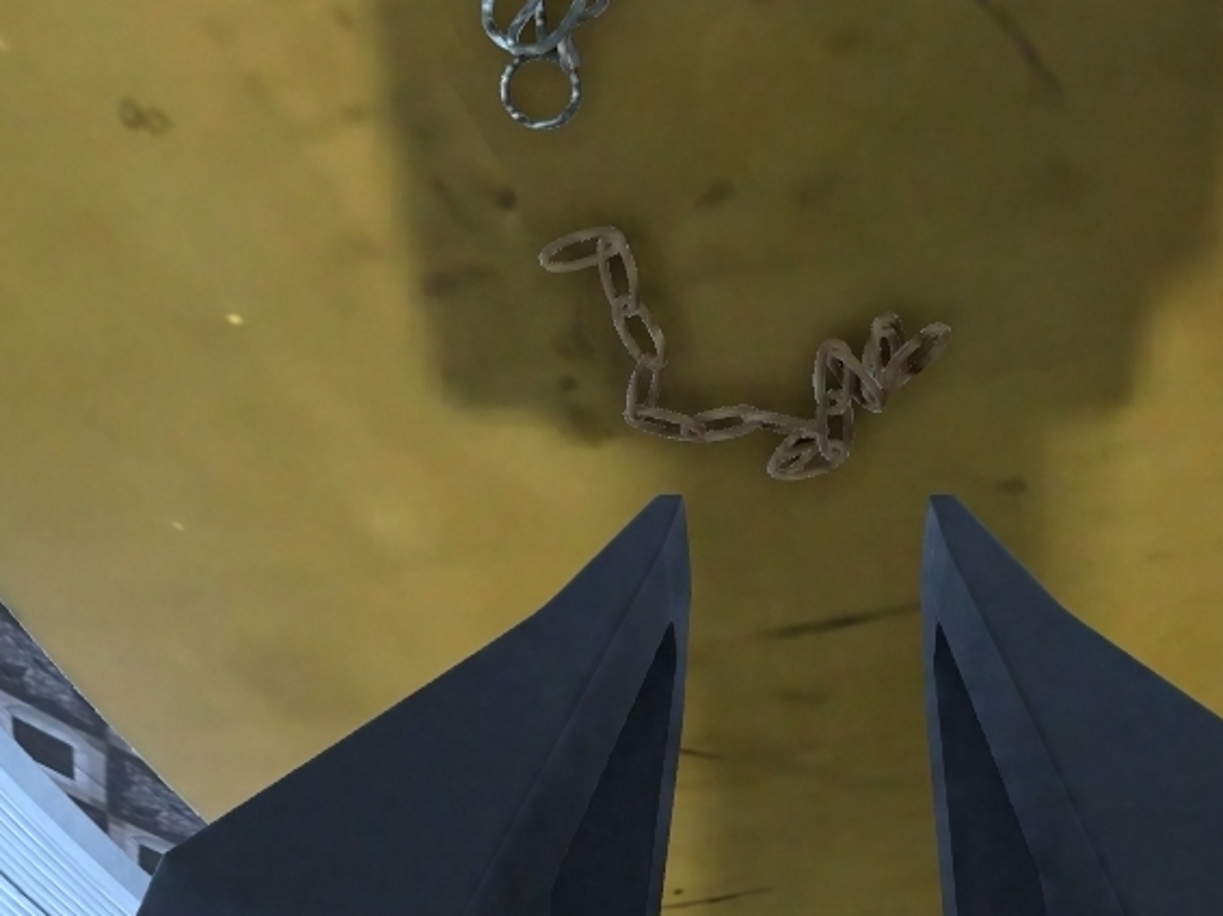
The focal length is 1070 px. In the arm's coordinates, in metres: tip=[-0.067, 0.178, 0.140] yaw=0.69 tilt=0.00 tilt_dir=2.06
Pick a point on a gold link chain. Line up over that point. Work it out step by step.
Gold link chain: at (785, 450)
Going straight down, the gripper lands at: (807, 332)
Offset right in the picture ≈ -0.003 m
Offset up in the picture ≈ -0.019 m
Picture right, in the arm's axes = (cos(yaw), sin(yaw)) = (cos(0.69), sin(0.69)) = (0.771, 0.637)
Picture up, in the arm's axes = (-sin(yaw), cos(yaw)) = (-0.637, 0.771)
Move = offset right × picture right + offset up × picture up = -0.003 × (0.771, 0.637) + (-0.019) × (-0.637, 0.771) = (0.010, -0.017) m
New position = tip + move = (-0.067, 0.178) + (0.010, -0.017) = (-0.057, 0.161) m
Length of the move = √(0.010² + (-0.017)²) = 0.01972 m
Lined up already (within 0.02 m)? 0.01972 < 0.02, so yes
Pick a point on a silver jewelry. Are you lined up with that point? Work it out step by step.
Silver jewelry: at (562, 42)
Going straight down, the gripper lands at: (807, 332)
Offset right in the picture ≈ -0.031 m
Offset up in the picture ≈ 0.047 m
Picture right, in the arm's axes = (cos(yaw), sin(yaw)) = (cos(0.69), sin(0.69)) = (0.771, 0.637)
Picture up, in the arm's axes = (-sin(yaw), cos(yaw)) = (-0.637, 0.771)
Move = offset right × picture right + offset up × picture up = -0.031 × (0.771, 0.637) + 0.047 × (-0.637, 0.771) = (-0.054, 0.016) m
New position = tip + move = (-0.067, 0.178) + (-0.054, 0.016) = (-0.121, 0.194) m
Length of the move = √((-0.054)² + 0.016²) = 0.056 m
Lined up (within 0.02 m)? 0.056 ≥ 0.02, so no
